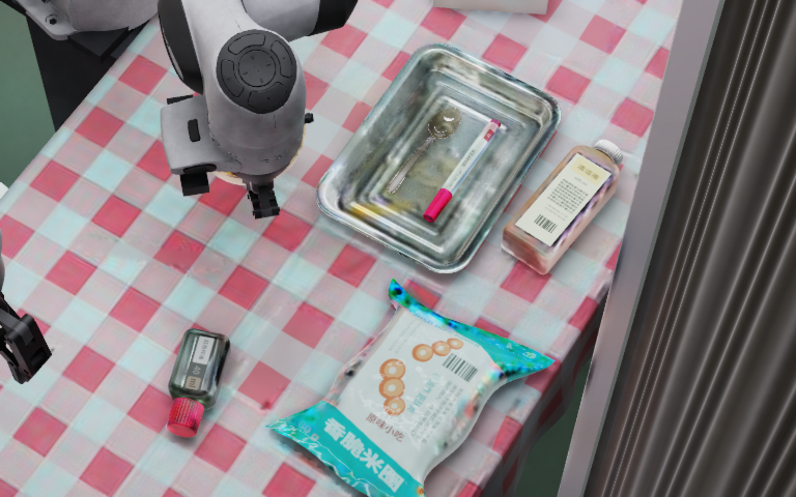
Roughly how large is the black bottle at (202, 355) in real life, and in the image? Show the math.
Physical span ≈ 7.3 cm
Opposite edges: (190, 398), (210, 332)
Span in pixels = sqrt((210 - 190)^2 + (398 - 332)^2) = 69 px
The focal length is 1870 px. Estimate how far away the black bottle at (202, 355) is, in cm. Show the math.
Depth = focal length * physical span / span in pixels = 1870 * 7.3 / 69 = 197.8 cm
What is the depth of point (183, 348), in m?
1.87
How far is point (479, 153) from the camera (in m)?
2.01
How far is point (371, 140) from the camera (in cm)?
202.3
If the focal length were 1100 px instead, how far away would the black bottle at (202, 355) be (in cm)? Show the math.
Depth = focal length * physical span / span in pixels = 1100 * 7.3 / 69 = 116.4 cm
